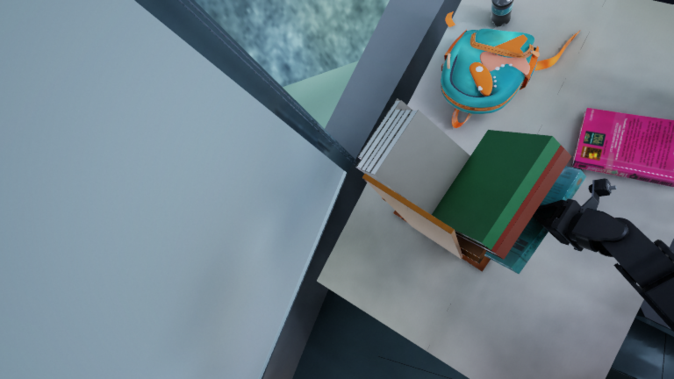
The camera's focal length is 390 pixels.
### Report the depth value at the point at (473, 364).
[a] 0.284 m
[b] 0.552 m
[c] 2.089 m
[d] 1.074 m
d

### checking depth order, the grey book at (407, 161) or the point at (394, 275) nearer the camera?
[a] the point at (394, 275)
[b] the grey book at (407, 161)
b

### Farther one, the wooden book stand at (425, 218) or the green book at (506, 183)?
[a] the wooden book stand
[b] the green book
b

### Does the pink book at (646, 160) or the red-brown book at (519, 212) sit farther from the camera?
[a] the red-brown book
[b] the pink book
b

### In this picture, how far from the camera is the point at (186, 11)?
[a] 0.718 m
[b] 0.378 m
a

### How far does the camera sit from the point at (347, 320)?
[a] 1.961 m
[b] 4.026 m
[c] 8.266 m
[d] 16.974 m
a

